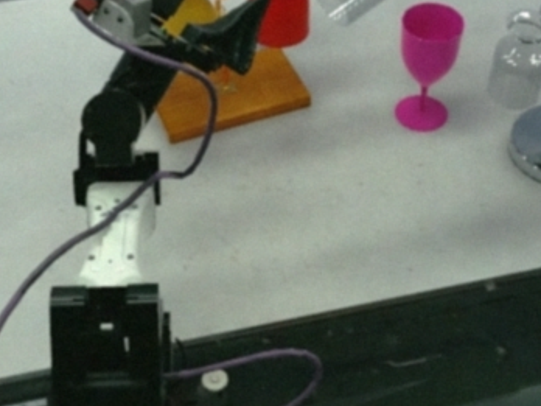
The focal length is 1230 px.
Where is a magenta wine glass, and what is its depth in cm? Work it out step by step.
Pixel: (429, 53)
Endpoints: (425, 132), (434, 3)
Size in pixels = √((434 − 425)² + (132 − 3)²) = 129 px
Actual size ≈ 18.3 cm
Depth = focal length × actual size ÷ size in pixels = 1230 × 18.3 ÷ 129 = 174.5 cm
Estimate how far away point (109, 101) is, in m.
1.14
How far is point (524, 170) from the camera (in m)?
1.66
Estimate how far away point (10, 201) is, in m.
1.62
